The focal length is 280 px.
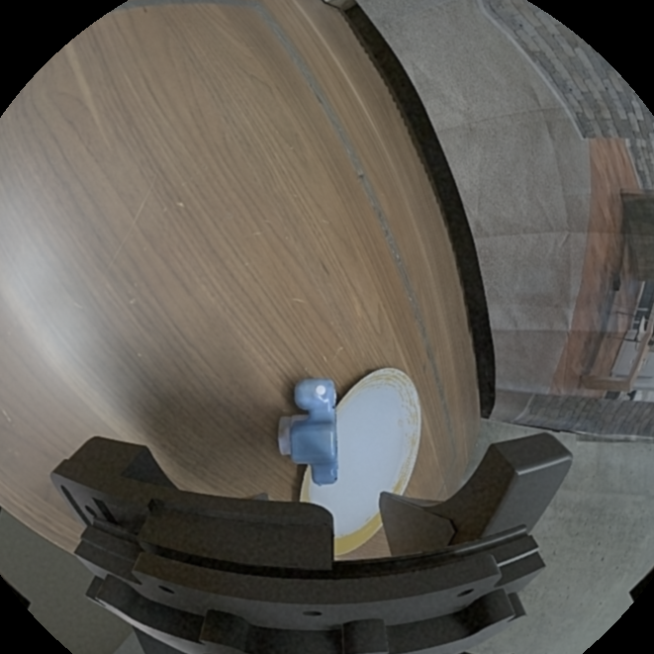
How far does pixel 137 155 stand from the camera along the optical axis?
0.429 feet

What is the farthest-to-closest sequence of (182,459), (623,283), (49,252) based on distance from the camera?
(623,283), (182,459), (49,252)

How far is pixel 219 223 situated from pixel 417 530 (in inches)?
8.50

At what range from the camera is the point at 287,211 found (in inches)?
9.01

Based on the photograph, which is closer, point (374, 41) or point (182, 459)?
point (182, 459)

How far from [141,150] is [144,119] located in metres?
0.030

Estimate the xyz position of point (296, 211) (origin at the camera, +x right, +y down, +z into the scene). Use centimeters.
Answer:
(-2.8, -10.6, 23.6)

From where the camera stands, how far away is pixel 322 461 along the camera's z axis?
0.177 meters

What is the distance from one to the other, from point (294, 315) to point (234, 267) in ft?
0.224

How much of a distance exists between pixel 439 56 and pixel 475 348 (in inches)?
29.08

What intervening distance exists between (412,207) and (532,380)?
22.13 inches

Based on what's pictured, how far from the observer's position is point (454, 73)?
280 mm

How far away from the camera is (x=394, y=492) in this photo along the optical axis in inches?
14.76

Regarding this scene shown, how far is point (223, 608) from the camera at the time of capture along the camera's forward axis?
0.021 m

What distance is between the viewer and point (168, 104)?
0.138 metres

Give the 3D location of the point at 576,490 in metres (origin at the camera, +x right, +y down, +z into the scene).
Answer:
(0.818, 0.510, 0.513)

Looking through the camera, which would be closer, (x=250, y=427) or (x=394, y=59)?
(x=250, y=427)

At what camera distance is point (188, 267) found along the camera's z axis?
168mm

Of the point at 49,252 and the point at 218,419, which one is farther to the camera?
the point at 218,419

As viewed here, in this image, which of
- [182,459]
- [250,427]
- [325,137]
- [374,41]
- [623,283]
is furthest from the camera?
[374,41]

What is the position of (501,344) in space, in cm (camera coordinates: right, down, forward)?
(43.5, 3.8, 59.2)

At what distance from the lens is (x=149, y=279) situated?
5.86 inches

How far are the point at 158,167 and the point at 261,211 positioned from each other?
92 mm
